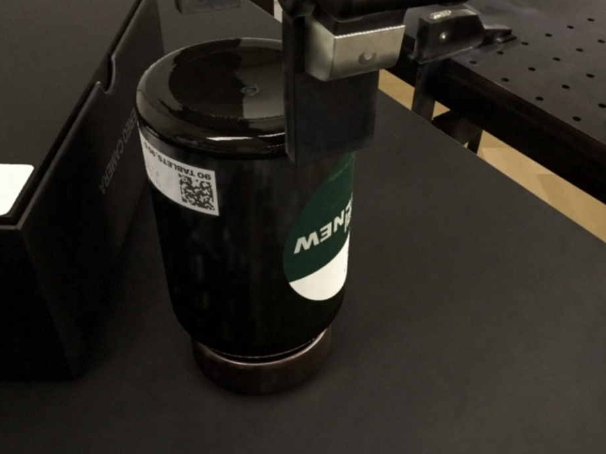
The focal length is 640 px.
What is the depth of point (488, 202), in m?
0.34
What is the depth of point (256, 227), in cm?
17.9
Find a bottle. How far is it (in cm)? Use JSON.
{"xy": [213, 149], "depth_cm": 16.3}
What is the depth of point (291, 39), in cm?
13.3
